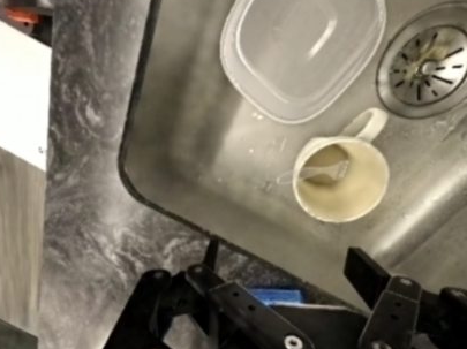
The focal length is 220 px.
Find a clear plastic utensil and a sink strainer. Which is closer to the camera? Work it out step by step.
Clear plastic utensil: pixel (294, 177), depth ~ 22.9 cm
Sink strainer: pixel (414, 74), depth ~ 29.3 cm
Comparison: 22.9 < 29.3
Closer: clear plastic utensil
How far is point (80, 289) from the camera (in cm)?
34.6
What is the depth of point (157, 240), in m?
0.273
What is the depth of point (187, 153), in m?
0.366
